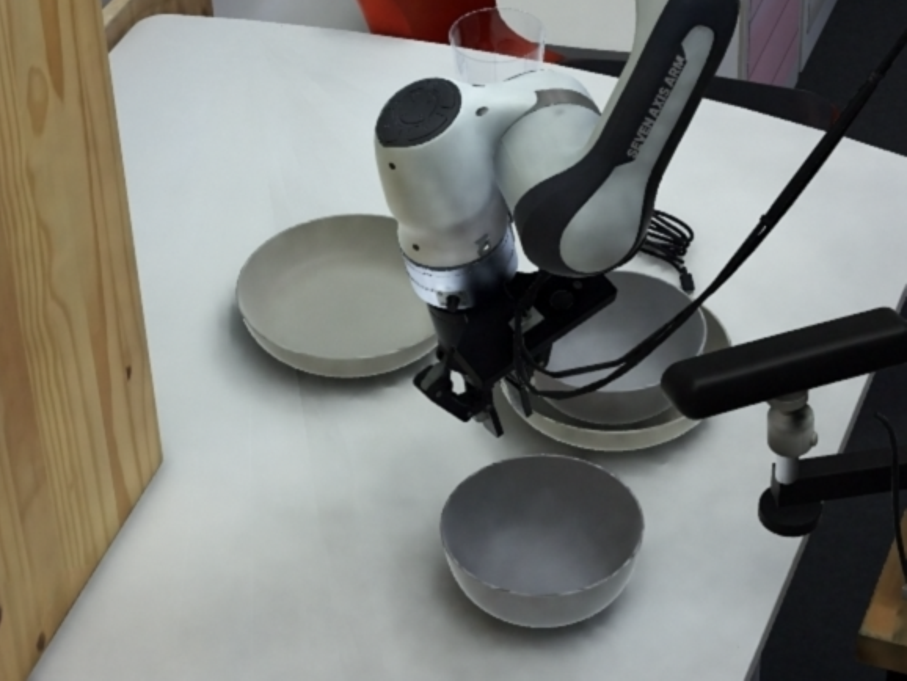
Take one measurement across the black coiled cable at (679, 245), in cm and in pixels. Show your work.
True size: about 3.9 cm
Opposite edges: (665, 261), (693, 231)
Apparent size = sqrt((693 - 665)^2 + (261 - 231)^2) = 41 px
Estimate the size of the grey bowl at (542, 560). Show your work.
True size: about 16.6 cm
Opposite edges: (442, 540), (641, 540)
Apparent size = 641 - 442 = 199 px
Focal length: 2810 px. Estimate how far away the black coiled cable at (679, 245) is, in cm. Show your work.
Distance = focal length * true size / apparent size = 2810 * 3.9 / 41 = 267.3 cm
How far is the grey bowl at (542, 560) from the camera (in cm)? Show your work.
Distance = focal length * true size / apparent size = 2810 * 16.6 / 199 = 234.4 cm
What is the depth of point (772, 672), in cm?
325.0
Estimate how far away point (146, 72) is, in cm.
297.6
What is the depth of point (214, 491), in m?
2.47
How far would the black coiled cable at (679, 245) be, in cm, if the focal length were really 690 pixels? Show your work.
Distance = focal length * true size / apparent size = 690 * 3.9 / 41 = 65.6 cm
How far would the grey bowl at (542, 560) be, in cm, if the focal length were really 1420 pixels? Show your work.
Distance = focal length * true size / apparent size = 1420 * 16.6 / 199 = 118.5 cm
